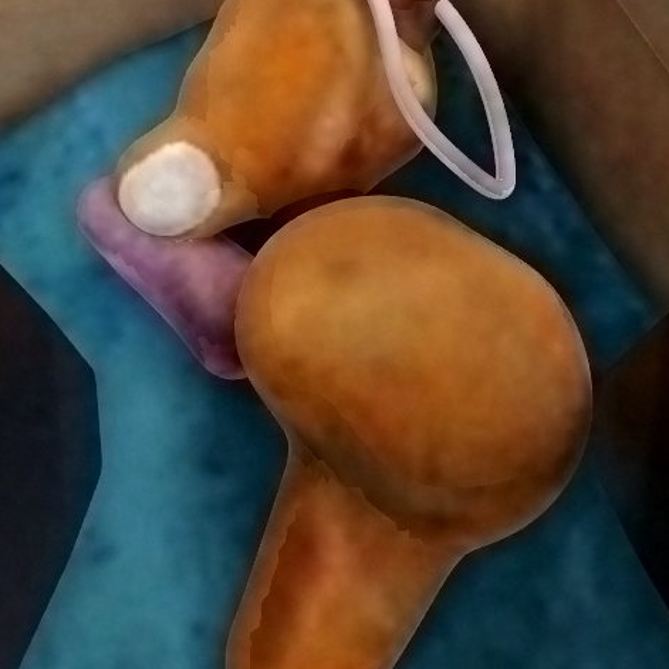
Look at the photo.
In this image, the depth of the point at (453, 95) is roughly 128 mm.
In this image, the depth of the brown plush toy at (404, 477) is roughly 90 mm.
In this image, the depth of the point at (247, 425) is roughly 117 mm.
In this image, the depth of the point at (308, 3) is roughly 97 mm.
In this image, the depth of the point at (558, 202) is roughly 123 mm.
